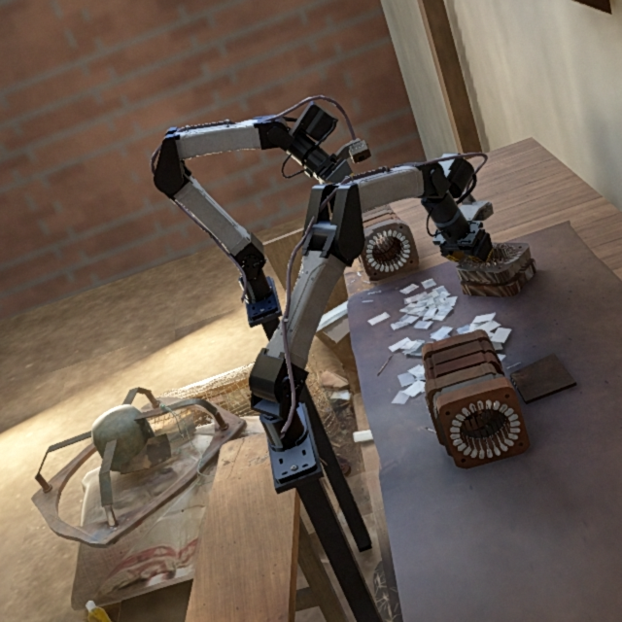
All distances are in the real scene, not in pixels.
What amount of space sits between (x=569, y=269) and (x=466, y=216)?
0.227m

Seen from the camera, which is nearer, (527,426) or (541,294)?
(527,426)

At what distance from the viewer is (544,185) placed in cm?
198.1

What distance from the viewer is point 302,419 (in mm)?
1380

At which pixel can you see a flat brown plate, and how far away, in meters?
(526, 378), 1.303 meters

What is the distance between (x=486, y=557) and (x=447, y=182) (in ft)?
2.400

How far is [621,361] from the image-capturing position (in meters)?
1.269

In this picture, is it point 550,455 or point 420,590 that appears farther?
point 550,455

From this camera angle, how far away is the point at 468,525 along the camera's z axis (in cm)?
107.2

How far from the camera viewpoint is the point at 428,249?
6.192ft

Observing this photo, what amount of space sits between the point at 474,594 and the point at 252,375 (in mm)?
511

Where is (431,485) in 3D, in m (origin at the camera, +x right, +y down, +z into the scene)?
(0.178, 0.256, 1.166)

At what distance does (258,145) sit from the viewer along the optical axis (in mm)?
1715

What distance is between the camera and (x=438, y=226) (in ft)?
5.100

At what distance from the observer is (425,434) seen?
1.276 meters

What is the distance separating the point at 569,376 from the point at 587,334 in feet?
0.423

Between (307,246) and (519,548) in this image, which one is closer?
(519,548)

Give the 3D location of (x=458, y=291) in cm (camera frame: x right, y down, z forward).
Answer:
(30.6, -4.1, 165.4)

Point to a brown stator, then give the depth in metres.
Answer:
(463,452), 1.159 metres
